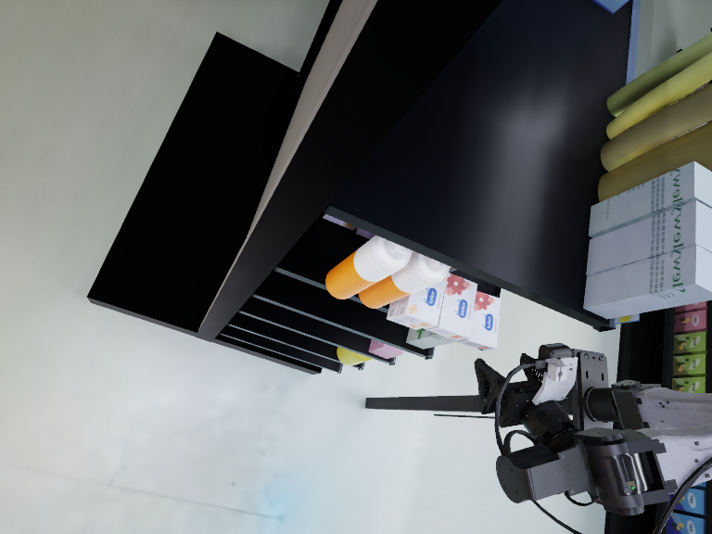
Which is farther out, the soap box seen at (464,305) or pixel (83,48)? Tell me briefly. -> Looks like pixel (83,48).
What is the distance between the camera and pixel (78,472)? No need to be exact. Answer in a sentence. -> The depth is 155 centimeters.
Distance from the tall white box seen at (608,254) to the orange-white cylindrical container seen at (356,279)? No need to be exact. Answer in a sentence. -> I get 34 centimeters.
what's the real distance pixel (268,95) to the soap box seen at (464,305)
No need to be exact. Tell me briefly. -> approx 153 centimeters
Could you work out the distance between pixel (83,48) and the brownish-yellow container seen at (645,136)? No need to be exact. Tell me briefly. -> Estimated: 203 centimeters.
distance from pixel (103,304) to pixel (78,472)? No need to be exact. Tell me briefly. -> Roughly 54 centimeters in a straight line.
